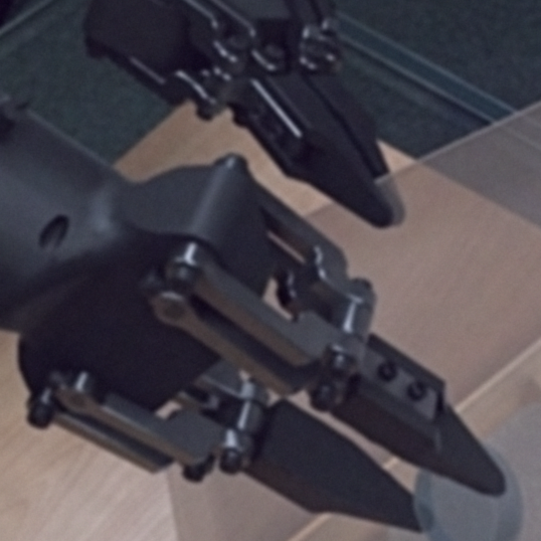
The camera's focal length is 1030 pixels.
- From this vantage point, how far off is the spot at pixel (290, 50)?
- About 354 millimetres.
- Does the spot at pixel (91, 244) lie farther from the camera than the spot at pixel (27, 449)? (Y/N)
- N.
- please estimate depth for the spot at pixel (46, 536)
- About 620 millimetres.
- When you look at this picture and think about how far things are from the camera, which would you say is nearer, the spot at pixel (48, 55) or the spot at pixel (182, 27)?
- The spot at pixel (182, 27).
- Need depth of the spot at pixel (349, 42) from the camera.
- About 1692 millimetres.
- How far are the spot at pixel (46, 536) and the spot at pixel (27, 449) from each other?
- About 58 millimetres.
